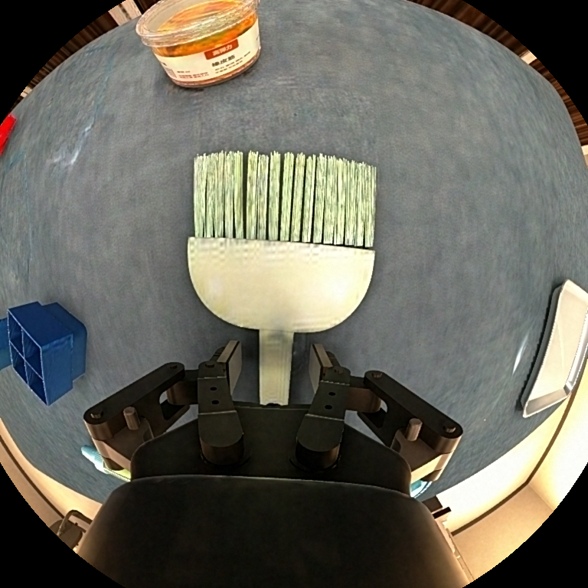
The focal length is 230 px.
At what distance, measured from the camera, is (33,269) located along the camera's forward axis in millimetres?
136

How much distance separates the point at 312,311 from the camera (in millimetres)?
147

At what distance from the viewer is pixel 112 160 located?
0.424ft

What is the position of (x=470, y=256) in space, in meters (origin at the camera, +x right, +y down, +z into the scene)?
(0.150, -0.031, 0.157)

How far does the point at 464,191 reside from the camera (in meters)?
0.15

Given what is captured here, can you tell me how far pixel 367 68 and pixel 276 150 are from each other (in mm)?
124

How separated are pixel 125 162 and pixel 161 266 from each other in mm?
95

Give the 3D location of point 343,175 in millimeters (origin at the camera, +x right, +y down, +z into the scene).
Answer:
(32, -77, 137)

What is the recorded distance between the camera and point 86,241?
138 mm

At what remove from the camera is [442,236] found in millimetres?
153

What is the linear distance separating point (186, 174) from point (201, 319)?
104 millimetres

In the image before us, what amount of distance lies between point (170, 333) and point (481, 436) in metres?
0.38

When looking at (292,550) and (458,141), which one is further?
(458,141)

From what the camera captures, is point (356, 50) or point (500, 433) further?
point (500, 433)

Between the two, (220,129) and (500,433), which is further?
(500,433)

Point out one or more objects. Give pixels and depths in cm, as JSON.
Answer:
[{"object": "hand brush", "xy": [227, 280], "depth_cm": 14.2}, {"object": "blue box", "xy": [37, 331], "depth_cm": 9.7}]

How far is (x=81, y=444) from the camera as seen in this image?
17.1 cm

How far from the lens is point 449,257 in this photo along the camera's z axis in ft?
0.51
